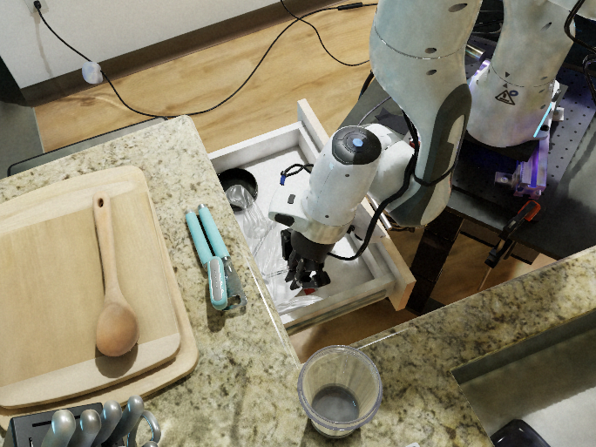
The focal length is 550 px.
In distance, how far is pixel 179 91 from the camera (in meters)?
2.324

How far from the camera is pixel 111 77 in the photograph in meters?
2.365

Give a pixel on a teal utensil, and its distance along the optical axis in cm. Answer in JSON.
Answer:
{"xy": [224, 289], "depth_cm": 85.8}

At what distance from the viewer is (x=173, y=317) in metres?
0.849

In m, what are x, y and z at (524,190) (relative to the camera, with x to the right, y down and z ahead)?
(0.428, -0.061, 1.108)

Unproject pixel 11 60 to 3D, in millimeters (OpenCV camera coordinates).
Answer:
(-1111, -632, 2106)

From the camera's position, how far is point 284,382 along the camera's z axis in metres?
0.827

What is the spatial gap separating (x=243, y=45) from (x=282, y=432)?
1999mm

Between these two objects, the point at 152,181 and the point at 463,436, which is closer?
the point at 463,436

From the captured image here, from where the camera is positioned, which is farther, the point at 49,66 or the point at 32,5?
the point at 49,66

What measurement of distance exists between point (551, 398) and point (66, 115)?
2050 mm

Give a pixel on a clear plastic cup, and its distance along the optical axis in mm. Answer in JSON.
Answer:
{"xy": [328, 398], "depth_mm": 810}

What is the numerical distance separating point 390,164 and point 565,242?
0.454 m

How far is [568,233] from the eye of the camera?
3.598ft

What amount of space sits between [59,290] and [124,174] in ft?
0.838

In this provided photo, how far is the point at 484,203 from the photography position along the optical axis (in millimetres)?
1134

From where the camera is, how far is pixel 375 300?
102.2 cm

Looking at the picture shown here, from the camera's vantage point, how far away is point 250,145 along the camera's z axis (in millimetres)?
1166

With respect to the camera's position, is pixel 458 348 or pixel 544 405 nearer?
pixel 458 348
